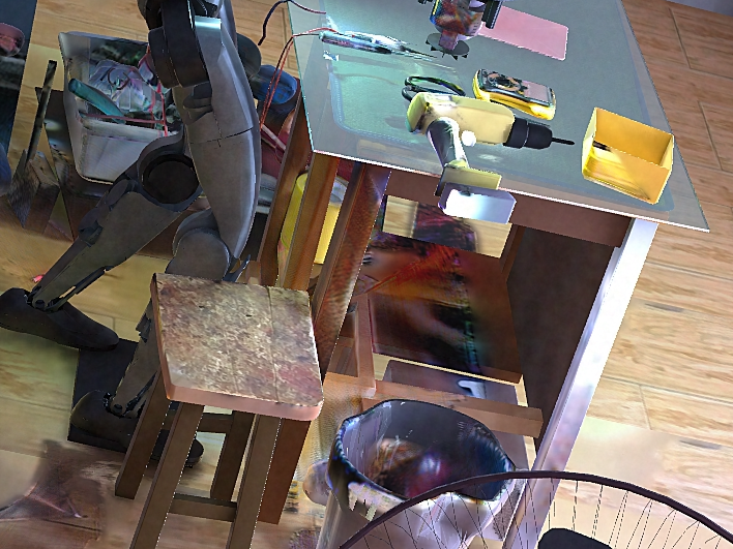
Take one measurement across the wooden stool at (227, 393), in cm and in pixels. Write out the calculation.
Physical span ≈ 35.1 cm
Edge pixels: (206, 517), (247, 283)
Span in the image = √((247 - 206)² + (517 - 283)²) = 238 px
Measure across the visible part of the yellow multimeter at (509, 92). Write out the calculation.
Physical span ≈ 12.3 cm
Edge pixels: (473, 82), (554, 105)
Span in the image = √((554 - 473)² + (105 - 82)²) = 84 px
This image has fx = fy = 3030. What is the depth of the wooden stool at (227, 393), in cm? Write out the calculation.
Depth = focal length × physical span / span in the image = 3030 × 35.1 / 238 = 446.9 cm
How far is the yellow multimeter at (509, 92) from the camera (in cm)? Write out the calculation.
Depth = focal length × physical span / span in the image = 3030 × 12.3 / 84 = 443.7 cm
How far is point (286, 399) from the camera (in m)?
4.128
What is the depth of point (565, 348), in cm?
461.3
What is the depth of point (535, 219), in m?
4.318
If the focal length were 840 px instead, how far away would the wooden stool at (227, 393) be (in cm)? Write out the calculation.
Depth = focal length × physical span / span in the image = 840 × 35.1 / 238 = 123.9 cm
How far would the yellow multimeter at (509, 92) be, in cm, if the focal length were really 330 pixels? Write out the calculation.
Depth = focal length × physical span / span in the image = 330 × 12.3 / 84 = 48.3 cm
